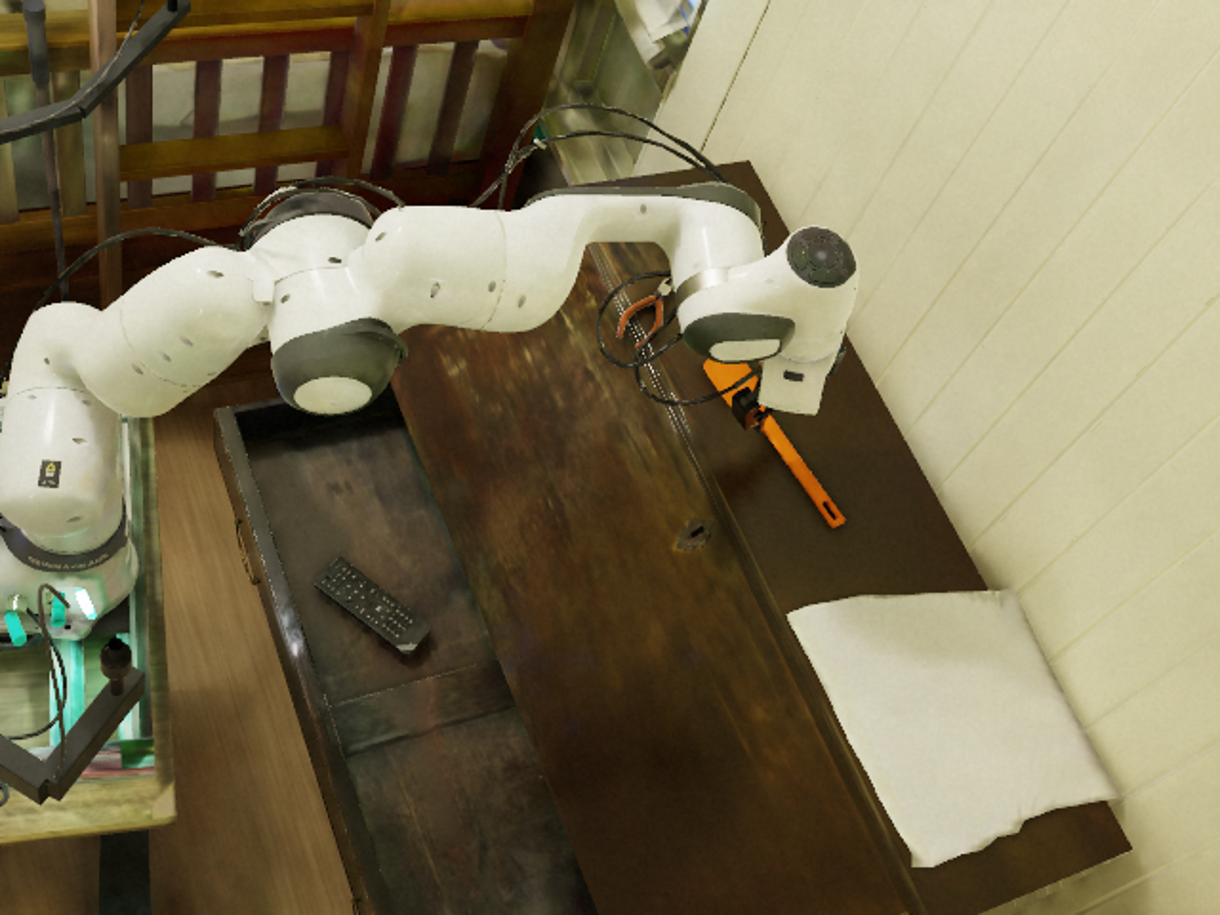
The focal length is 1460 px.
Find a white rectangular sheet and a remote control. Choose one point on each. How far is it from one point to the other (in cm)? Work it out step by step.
White rectangular sheet: at (971, 727), depth ≈ 162.7 cm
Remote control: at (359, 597), depth ≈ 190.5 cm
Difference across the image ≈ 73.9 cm
Depth difference = 190.5 − 162.7 = 27.8 cm
Distance = √(difference across the image² + depth difference²) = √(73.9² + 27.8²) = 79.0 cm
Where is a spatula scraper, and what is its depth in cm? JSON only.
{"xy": [788, 452], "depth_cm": 175.3}
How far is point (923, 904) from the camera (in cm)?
150.4
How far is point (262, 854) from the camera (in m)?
2.396
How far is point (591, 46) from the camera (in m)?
2.414
